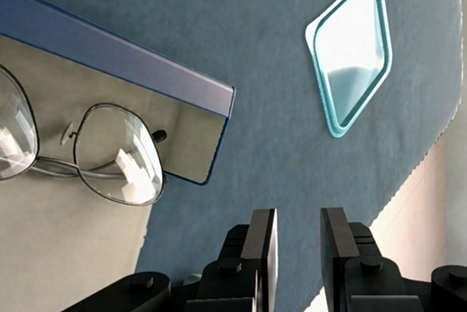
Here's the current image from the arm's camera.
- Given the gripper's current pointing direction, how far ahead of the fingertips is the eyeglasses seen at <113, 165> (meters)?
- 0.070 meters
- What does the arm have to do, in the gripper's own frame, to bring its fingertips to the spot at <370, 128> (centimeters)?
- Right 7.9 centimeters, down 3.5 centimeters and forward 35.9 centimeters
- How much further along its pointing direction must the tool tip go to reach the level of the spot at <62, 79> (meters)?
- 0.073 meters
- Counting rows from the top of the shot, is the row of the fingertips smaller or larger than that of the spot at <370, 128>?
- Larger
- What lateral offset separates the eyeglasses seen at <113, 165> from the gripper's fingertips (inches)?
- Left 3.2 inches
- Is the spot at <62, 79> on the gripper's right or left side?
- Left
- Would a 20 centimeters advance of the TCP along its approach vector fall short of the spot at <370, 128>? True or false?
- True
